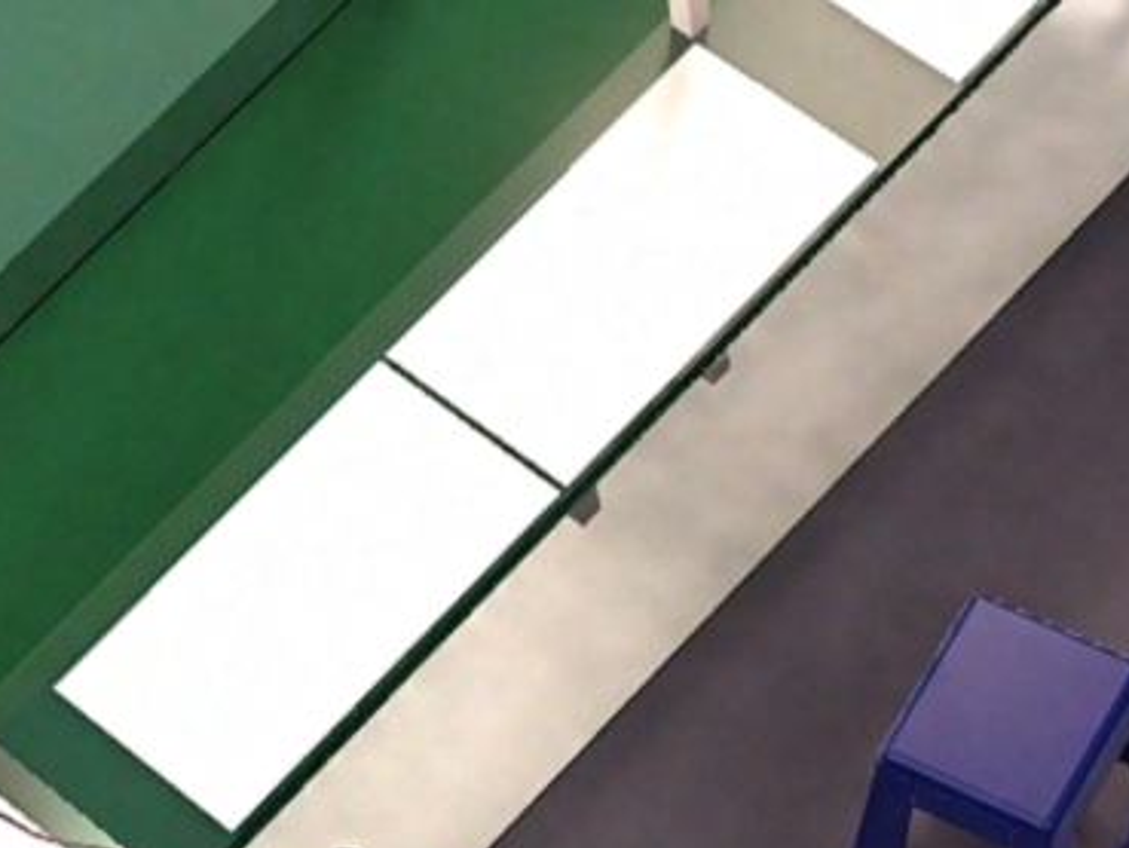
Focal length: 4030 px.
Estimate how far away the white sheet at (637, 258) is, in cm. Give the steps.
Real size ≈ 53.7 cm
Opposite edges: (474, 422), (789, 107)
Apparent size = √((789 - 474)² + (422 - 107)²) = 445 px
Depth = focal length × real size / apparent size = 4030 × 53.7 / 445 = 486.3 cm
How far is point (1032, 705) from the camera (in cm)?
464.2
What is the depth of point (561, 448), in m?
4.532
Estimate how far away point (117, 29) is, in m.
4.873
